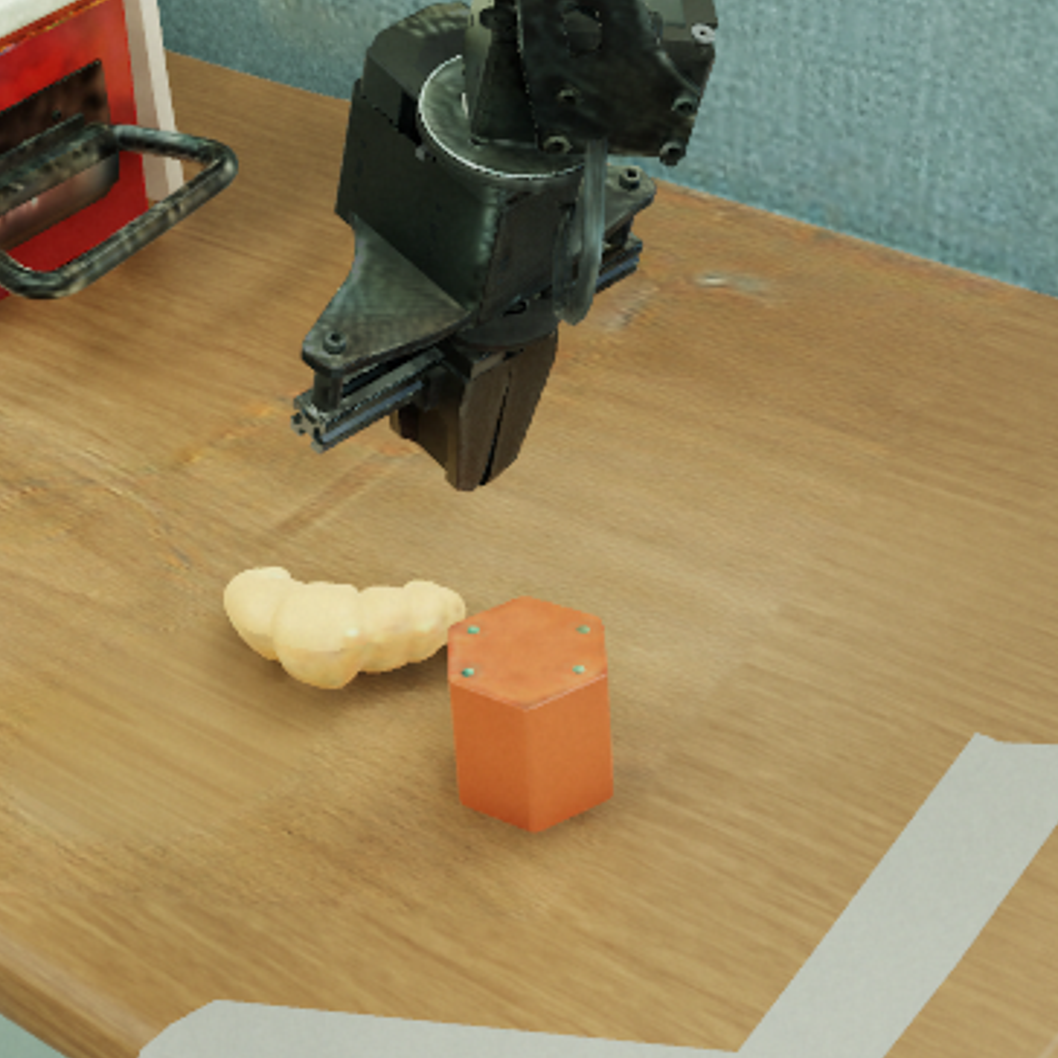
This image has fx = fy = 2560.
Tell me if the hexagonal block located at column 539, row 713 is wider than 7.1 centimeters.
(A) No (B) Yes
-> A
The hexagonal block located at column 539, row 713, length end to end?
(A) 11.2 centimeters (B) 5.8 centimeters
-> B
